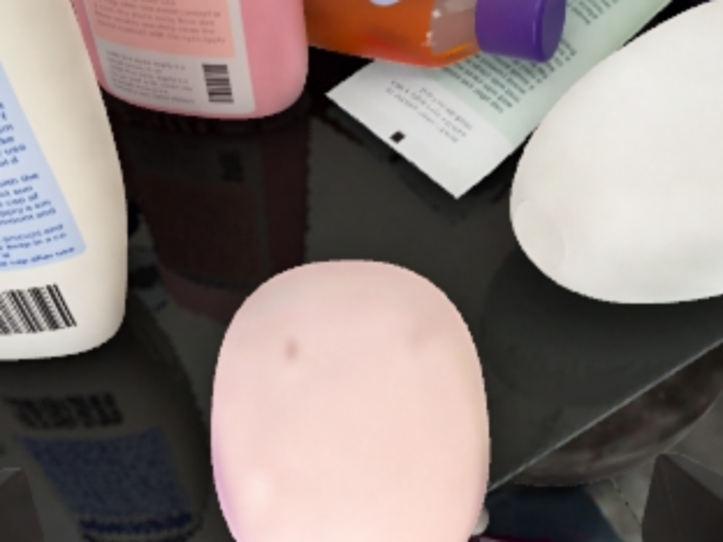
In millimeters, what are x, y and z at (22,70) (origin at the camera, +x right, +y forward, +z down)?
(-59, 154, -34)

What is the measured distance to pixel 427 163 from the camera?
26.2cm

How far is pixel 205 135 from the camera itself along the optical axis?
0.908ft

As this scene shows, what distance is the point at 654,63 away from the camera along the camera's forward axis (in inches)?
8.60

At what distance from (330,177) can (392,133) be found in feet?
0.076

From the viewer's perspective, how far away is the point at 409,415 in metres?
0.190

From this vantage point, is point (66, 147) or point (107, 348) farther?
point (107, 348)

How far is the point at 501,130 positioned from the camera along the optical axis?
0.264 metres

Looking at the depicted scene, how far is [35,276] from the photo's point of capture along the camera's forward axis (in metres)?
0.195

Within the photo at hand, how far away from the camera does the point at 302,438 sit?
186 mm

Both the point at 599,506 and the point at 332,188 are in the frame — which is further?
the point at 599,506

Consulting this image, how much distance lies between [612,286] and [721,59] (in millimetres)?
59

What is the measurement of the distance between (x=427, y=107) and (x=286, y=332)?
0.102 metres

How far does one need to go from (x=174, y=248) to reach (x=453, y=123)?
3.56 inches

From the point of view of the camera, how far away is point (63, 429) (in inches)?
8.53

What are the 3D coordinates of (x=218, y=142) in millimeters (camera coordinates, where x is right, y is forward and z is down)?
(-45, 275, -39)

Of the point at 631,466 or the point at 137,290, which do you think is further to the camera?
the point at 631,466

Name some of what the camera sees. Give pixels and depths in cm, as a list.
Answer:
- pink soap (351, 394): 19.2 cm
